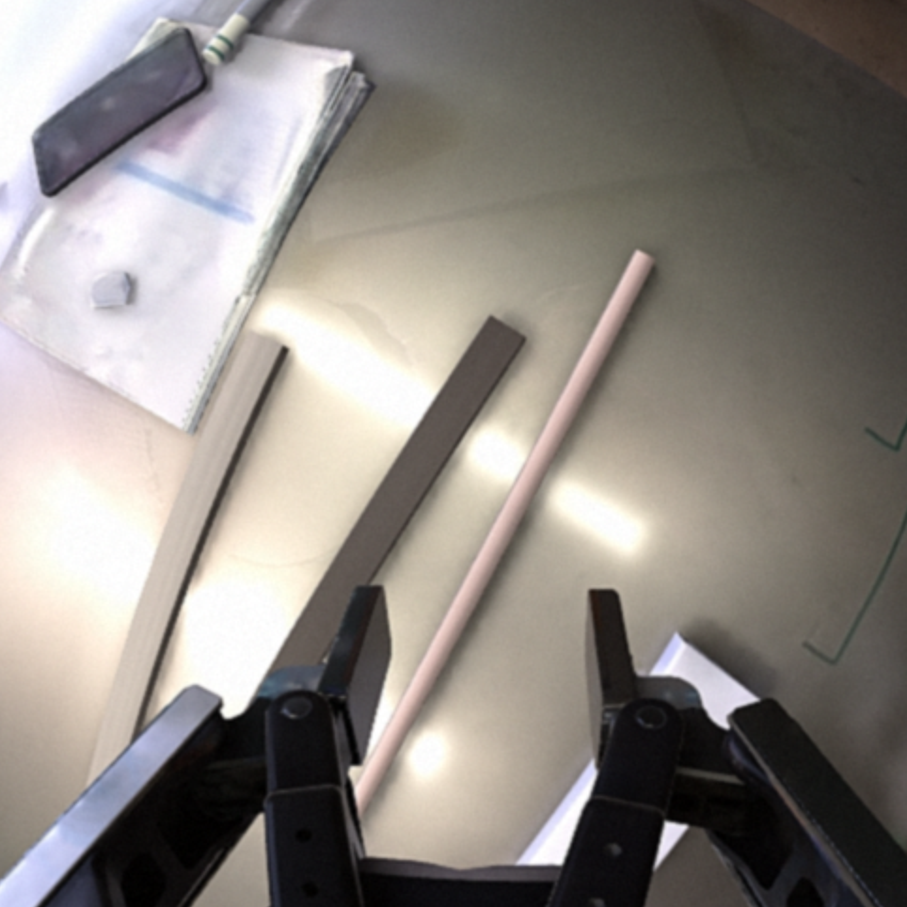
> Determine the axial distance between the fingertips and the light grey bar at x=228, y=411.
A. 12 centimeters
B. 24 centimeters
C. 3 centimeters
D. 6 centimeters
B. 24 centimeters
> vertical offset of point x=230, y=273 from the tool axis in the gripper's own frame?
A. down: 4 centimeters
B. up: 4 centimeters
B. up: 4 centimeters
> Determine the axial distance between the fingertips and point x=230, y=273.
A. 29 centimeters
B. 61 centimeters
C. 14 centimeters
A. 29 centimeters
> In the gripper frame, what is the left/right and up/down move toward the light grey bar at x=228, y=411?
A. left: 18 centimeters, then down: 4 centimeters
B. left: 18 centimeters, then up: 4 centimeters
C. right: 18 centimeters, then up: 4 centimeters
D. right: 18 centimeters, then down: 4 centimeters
A. left: 18 centimeters, then down: 4 centimeters
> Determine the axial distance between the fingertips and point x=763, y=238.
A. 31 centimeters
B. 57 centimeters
A. 31 centimeters
